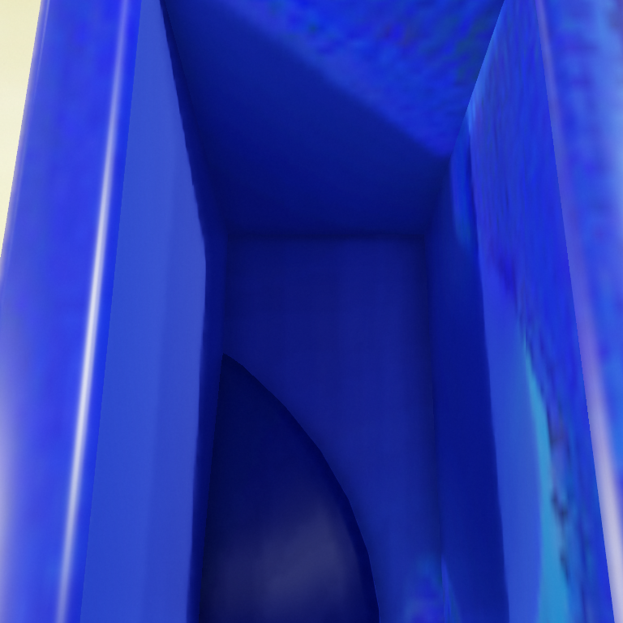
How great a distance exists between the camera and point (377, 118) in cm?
11.8

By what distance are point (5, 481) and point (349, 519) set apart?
3.42 inches

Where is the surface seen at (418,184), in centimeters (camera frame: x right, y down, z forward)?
(2.1, -2.4, 14.0)

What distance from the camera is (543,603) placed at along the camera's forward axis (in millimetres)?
77

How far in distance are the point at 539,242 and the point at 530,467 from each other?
2.5 cm

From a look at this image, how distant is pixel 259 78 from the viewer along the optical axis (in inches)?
4.27

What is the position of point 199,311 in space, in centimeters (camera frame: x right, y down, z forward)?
(-1.9, 0.0, 12.2)

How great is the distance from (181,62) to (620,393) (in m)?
0.075

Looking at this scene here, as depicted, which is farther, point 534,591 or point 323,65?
point 323,65

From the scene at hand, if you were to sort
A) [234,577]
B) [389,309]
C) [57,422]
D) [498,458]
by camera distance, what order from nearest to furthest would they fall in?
[57,422]
[498,458]
[234,577]
[389,309]

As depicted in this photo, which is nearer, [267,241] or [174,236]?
[174,236]

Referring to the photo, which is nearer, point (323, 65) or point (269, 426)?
point (323, 65)

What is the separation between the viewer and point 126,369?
0.244 feet

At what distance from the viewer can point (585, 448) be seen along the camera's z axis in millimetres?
65

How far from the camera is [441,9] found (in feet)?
0.311

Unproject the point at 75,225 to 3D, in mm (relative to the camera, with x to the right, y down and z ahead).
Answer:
(-22, -8, 69)

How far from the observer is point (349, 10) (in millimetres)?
95

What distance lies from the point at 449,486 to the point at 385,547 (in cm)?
2.0

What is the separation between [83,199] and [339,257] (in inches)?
3.70

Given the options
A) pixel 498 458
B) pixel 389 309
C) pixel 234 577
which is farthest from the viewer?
pixel 389 309

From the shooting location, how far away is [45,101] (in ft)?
0.242

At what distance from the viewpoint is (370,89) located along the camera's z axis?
11.1 centimetres

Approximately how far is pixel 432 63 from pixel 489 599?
76 mm
